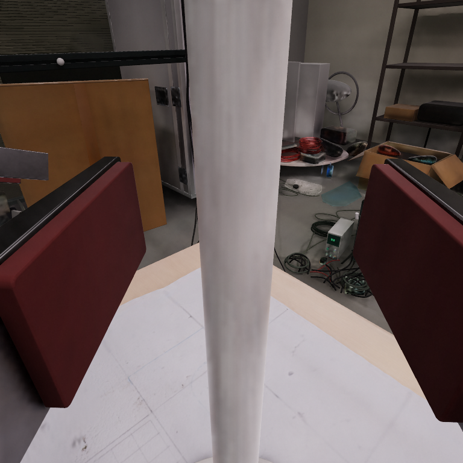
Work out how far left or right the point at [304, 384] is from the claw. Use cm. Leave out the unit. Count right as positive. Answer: 8.1
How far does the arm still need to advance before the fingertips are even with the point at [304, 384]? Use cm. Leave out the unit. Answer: 19.3
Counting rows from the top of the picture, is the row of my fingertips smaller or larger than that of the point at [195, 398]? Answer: Smaller
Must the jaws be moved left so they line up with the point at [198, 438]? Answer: Yes
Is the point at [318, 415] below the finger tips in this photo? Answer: Yes
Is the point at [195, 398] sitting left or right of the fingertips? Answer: left
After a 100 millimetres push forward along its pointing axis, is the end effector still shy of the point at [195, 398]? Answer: Yes
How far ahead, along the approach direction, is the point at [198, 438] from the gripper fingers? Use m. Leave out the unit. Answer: 0.124
